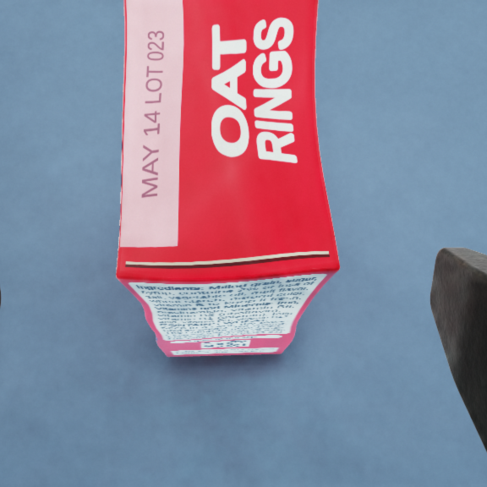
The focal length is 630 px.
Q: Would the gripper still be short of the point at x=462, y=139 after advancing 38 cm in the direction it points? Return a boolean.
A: False
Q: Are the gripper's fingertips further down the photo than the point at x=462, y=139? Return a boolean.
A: True.
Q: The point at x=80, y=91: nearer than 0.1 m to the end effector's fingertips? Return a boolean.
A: False
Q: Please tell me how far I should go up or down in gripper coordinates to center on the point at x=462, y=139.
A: Go 1.4 cm down.
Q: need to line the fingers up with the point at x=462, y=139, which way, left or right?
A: Right!
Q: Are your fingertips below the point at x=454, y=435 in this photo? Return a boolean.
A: False.
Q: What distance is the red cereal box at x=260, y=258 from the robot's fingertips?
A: The red cereal box at x=260, y=258 is 1.0 cm away.
